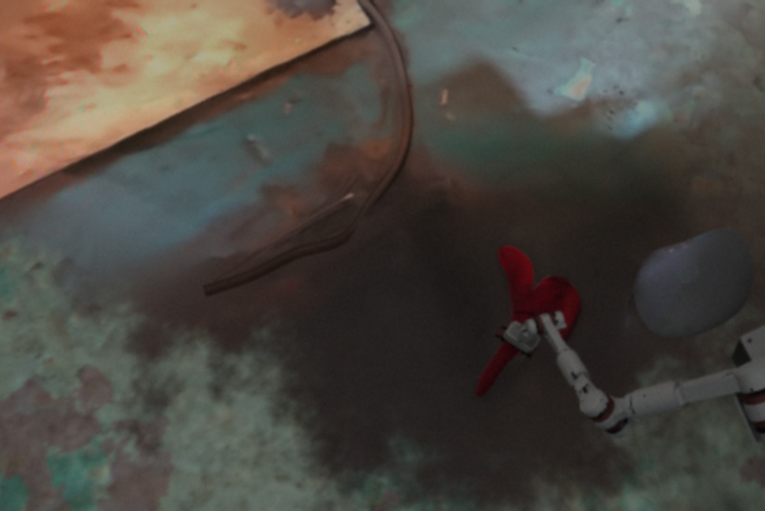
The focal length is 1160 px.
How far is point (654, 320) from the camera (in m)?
3.21
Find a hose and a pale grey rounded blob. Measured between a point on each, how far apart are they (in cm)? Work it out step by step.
Hose: at (407, 121), depth ≈ 351.0 cm
Pale grey rounded blob: at (709, 285), depth ≈ 318.5 cm
Difference across the image ≈ 98.1 cm
Depth difference = 351.0 − 318.5 = 32.5 cm
Straight-line distance = √(difference across the image² + depth difference²) = √(98.1² + 32.5²) = 103.3 cm
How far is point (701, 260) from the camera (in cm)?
320.2
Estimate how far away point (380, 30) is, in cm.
359.3
